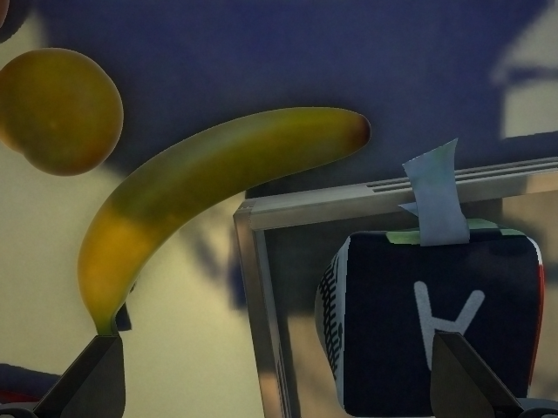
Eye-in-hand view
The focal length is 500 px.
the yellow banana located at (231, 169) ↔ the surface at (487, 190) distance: 116 mm
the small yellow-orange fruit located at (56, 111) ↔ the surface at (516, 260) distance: 198 mm
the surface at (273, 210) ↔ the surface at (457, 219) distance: 77 mm
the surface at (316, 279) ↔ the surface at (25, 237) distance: 165 mm
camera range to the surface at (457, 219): 185 mm
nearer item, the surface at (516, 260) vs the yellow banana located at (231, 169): the surface at (516, 260)
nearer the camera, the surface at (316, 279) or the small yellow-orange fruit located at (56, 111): the small yellow-orange fruit located at (56, 111)
